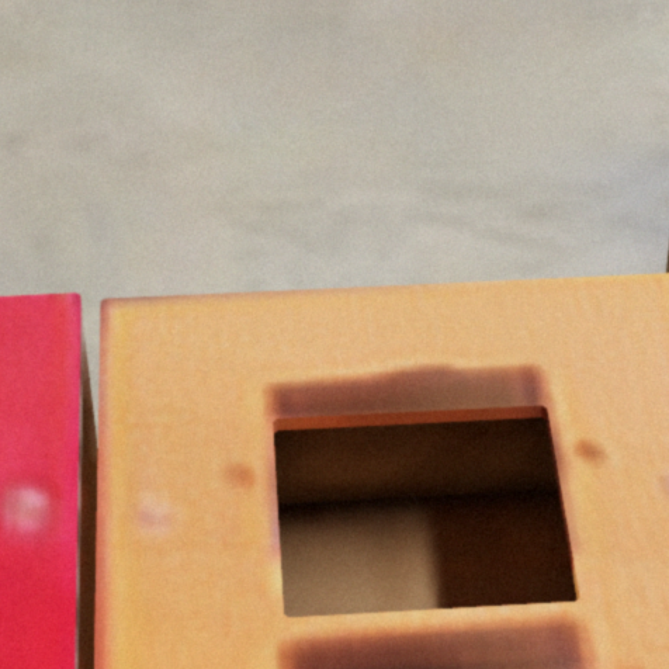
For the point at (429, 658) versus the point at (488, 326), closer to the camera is the point at (429, 658).
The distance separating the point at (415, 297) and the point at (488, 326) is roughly 12 millimetres.
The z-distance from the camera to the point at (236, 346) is 318 millimetres.
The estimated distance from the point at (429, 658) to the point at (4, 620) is 51 millimetres.
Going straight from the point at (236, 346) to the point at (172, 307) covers 12 millimetres.
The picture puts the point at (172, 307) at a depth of 324 millimetres.
